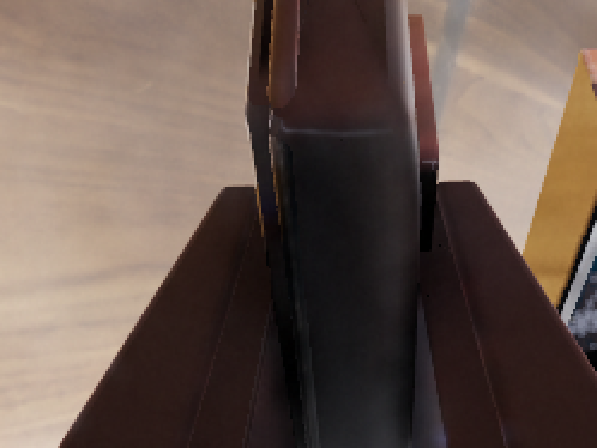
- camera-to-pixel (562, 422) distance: 4 centimetres
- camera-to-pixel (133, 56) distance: 25 centimetres
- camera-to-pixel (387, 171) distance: 5 centimetres
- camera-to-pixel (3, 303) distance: 24 centimetres
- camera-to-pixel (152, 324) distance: 5 centimetres
